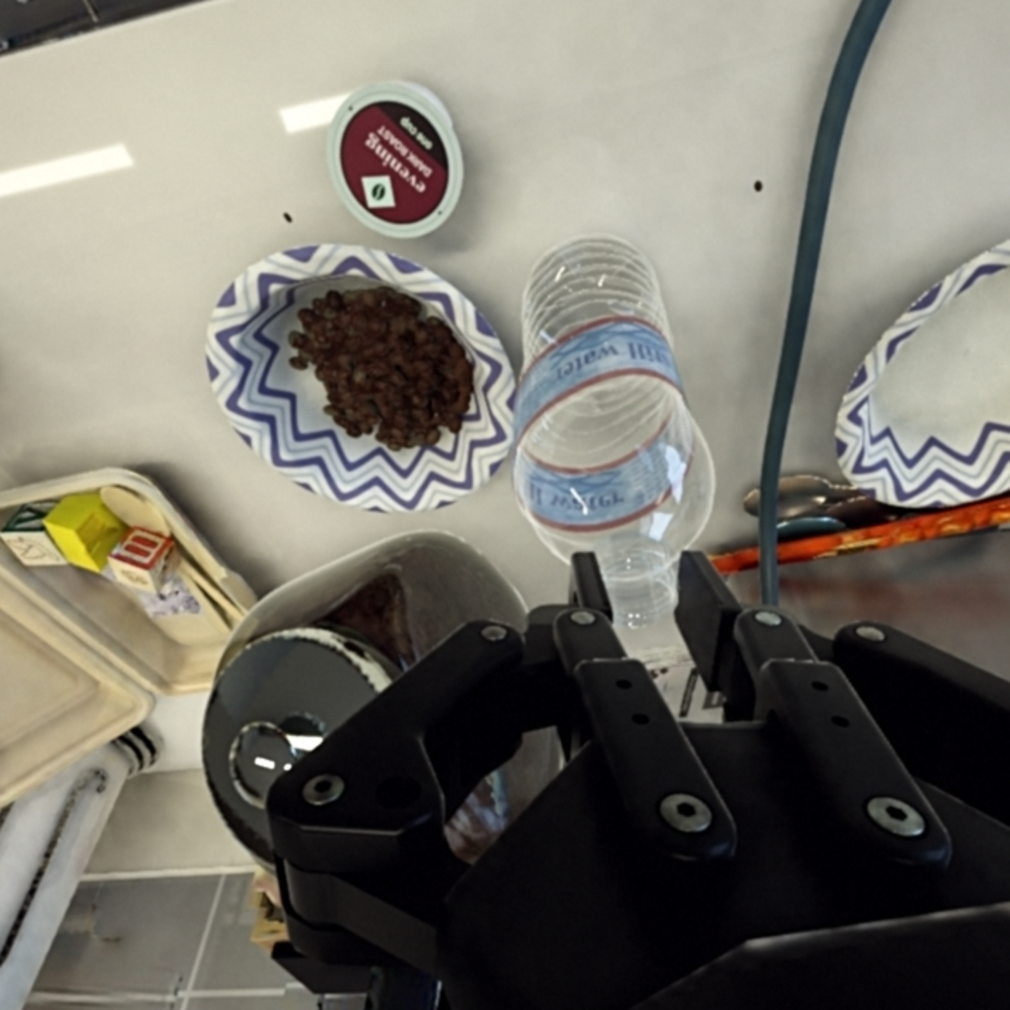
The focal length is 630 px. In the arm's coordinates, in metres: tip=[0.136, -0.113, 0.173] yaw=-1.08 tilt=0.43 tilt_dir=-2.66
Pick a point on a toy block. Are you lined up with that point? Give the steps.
Toy block: at (24, 543)
Going straight down, the gripper lands at: (588, 290)
Error right in the picture ~ -0.334 m
Error up in the picture ~ -0.152 m
Picture right, in the arm's axes = (cos(yaw), sin(yaw)) = (cos(-1.08), sin(-1.08)) = (0.471, -0.882)
Picture up, in the arm's axes = (-sin(yaw), cos(yaw)) = (0.882, 0.471)
Move = error right * picture right + error up * picture up = -0.334 * (0.471, -0.882) + (-0.152) * (0.882, 0.471) = (-0.291, 0.223) m
Target = tip + move = (0.136, -0.113) + (-0.291, 0.223) = (-0.155, 0.110) m
Distance to move = sqrt((-0.291)**2 + 0.223**2) = 0.367 m
Lined up (within 0.02 m)? 0.367 >= 0.02, so no
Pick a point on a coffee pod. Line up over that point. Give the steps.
Coffee pod: at (405, 131)
Going straight down, the gripper lands at: (588, 290)
Error right in the picture ~ -0.075 m
Error up in the picture ~ 0.073 m
Picture right, in the arm's axes = (cos(yaw), sin(yaw)) = (cos(-1.08), sin(-1.08)) = (0.471, -0.882)
Picture up, in the arm's axes = (-sin(yaw), cos(yaw)) = (0.882, 0.471)
Move = error right * picture right + error up * picture up = -0.075 * (0.471, -0.882) + 0.073 * (0.882, 0.471) = (0.029, 0.101) m
Target = tip + move = (0.136, -0.113) + (0.029, 0.101) = (0.165, -0.012) m
Distance to move = sqrt(0.029**2 + 0.101**2) = 0.105 m
Lined up before moving (within 0.02 m)? 0.105 >= 0.02, so no
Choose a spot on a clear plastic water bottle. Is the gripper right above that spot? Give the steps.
Clear plastic water bottle: at (583, 489)
Going straight down, the gripper lands at: (588, 290)
Error right in the picture ~ -0.014 m
Error up in the picture ~ 0.013 m (measured in the arm's xy plane; from this camera angle, the point appears below the landing spot)
Picture right, in the arm's axes = (cos(yaw), sin(yaw)) = (cos(-1.08), sin(-1.08)) = (0.471, -0.882)
Picture up, in the arm's axes = (-sin(yaw), cos(yaw)) = (0.882, 0.471)
Move = error right * picture right + error up * picture up = -0.014 * (0.471, -0.882) + 0.013 * (0.882, 0.471) = (0.005, 0.018) m
Target = tip + move = (0.136, -0.113) + (0.005, 0.018) = (0.141, -0.095) m
Distance to move = sqrt(0.005**2 + 0.018**2) = 0.019 m
Lined up (within 0.02 m)? 0.019 < 0.02, so yes
